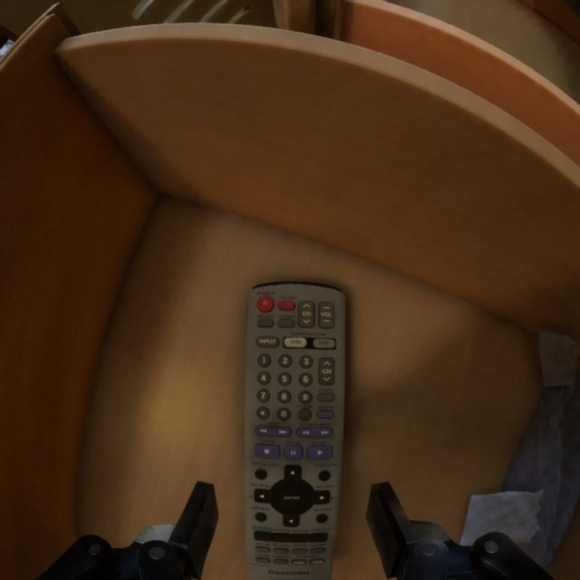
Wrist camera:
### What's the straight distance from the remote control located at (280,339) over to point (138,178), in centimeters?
12.4 cm.

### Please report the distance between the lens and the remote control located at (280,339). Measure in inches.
5.8 in.

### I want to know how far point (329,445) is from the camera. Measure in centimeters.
13.5 cm.

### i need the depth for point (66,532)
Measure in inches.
5.0 in.

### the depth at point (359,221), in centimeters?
12.6 cm.

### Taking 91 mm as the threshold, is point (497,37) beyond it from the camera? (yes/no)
Yes.

